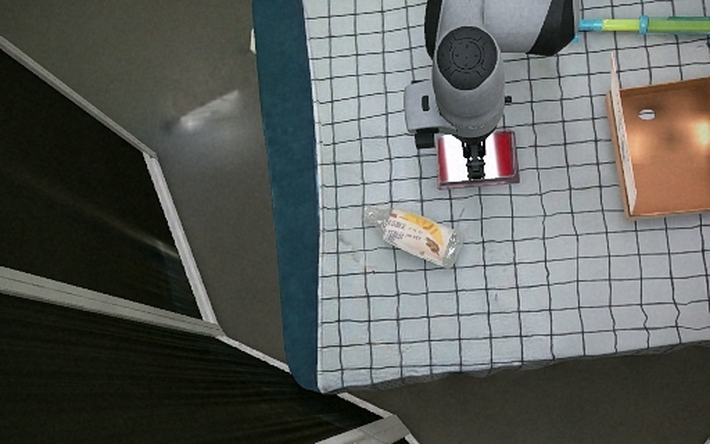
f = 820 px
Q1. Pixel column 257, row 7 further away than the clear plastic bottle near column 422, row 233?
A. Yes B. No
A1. A

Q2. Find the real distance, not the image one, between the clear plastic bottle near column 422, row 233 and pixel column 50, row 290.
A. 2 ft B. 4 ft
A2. A

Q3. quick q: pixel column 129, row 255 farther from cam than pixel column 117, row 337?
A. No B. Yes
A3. B

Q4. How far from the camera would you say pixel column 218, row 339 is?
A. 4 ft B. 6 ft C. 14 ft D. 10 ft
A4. B

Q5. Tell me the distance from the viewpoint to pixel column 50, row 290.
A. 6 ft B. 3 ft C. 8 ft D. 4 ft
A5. D

